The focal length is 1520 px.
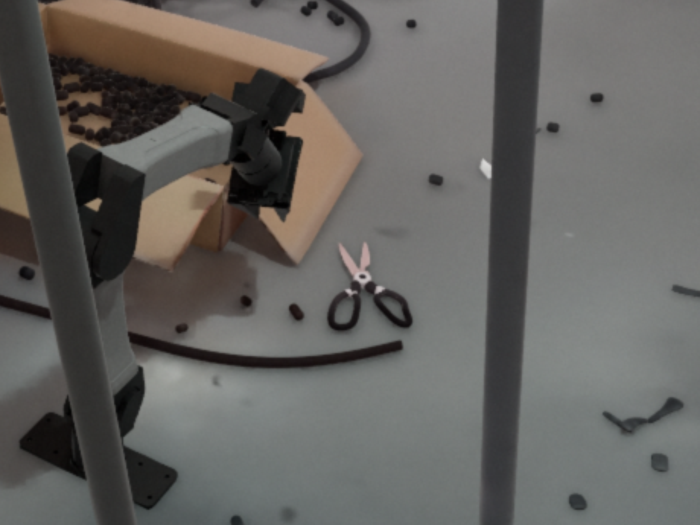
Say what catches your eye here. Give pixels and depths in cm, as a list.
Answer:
- long black rubber cord (134, 340): 207.6 cm

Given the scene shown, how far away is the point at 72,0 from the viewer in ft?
8.38

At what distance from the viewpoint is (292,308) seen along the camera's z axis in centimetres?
215.5

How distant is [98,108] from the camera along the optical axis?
2431 mm

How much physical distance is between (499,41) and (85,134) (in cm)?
128.5

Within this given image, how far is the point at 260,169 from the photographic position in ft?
6.27

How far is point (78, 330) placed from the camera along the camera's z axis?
4.064 ft

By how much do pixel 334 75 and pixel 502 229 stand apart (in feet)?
4.46

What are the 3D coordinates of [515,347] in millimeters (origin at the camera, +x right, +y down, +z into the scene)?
(154, 80, 1421)

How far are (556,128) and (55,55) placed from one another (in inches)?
33.47

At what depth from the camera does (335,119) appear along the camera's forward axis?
2.44 meters

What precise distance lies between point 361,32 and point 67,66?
54.5 cm

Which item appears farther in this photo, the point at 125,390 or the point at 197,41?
the point at 197,41

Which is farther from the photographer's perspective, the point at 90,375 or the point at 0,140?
the point at 0,140

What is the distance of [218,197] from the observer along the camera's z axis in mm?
2170

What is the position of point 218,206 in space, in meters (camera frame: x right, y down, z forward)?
(-0.190, -0.081, 2.200)

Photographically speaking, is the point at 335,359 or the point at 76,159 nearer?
the point at 76,159

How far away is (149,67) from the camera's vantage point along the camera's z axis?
2.50 meters
